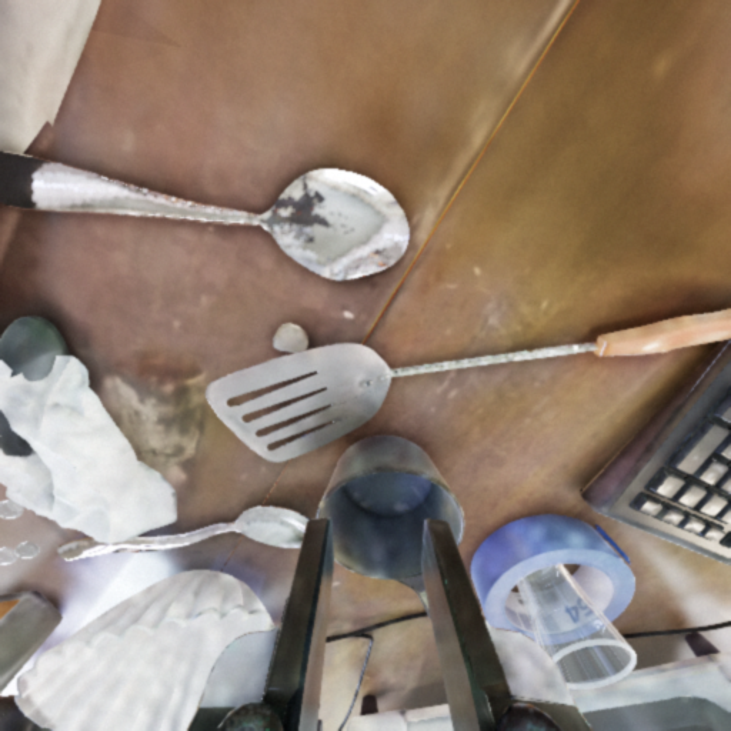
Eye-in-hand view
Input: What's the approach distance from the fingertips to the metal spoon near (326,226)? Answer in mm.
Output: 86 millimeters.
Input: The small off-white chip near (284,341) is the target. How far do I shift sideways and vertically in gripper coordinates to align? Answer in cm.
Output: 4.9 centimeters to the left and 4.3 centimeters up.
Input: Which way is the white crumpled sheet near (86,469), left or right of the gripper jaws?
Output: Left.
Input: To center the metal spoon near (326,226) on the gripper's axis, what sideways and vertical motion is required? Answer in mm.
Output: 23 millimeters to the left and 102 millimeters up.
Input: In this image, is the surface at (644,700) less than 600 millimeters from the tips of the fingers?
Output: Yes.
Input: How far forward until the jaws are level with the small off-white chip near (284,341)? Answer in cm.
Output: 8.4 centimeters.
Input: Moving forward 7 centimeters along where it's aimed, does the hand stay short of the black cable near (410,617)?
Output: Yes.
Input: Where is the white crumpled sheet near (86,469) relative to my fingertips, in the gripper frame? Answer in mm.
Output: 157 millimeters to the left, 22 millimeters down and 59 millimeters forward.
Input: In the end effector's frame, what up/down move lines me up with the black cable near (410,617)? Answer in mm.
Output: 216 millimeters down.
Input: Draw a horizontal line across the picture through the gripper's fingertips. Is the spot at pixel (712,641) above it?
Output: No.
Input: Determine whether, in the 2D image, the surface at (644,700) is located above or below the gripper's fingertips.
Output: Below.
